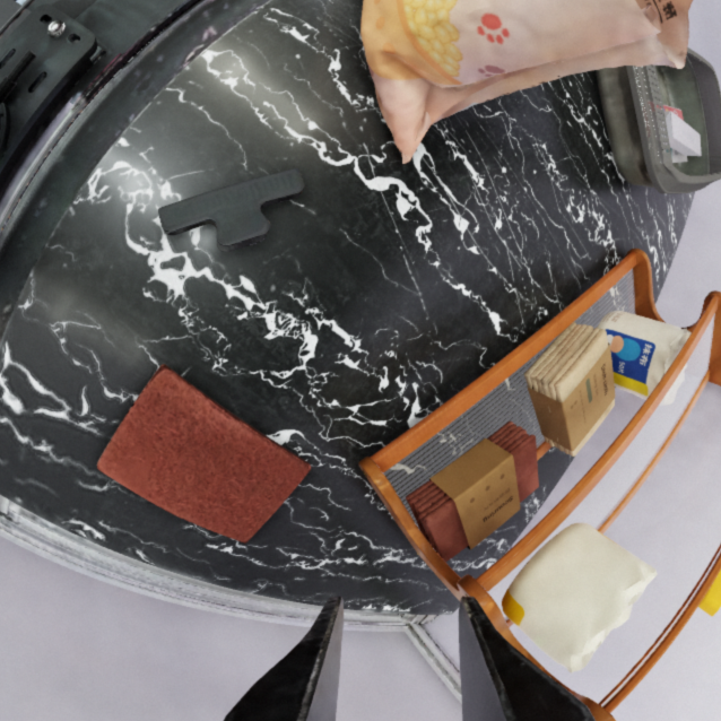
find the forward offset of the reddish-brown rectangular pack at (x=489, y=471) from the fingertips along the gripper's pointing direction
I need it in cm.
21.7cm or so.
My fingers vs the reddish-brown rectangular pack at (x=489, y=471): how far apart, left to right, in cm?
Estimate: 9.6cm right.
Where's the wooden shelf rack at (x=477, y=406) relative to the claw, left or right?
Right, as far as I can tell.
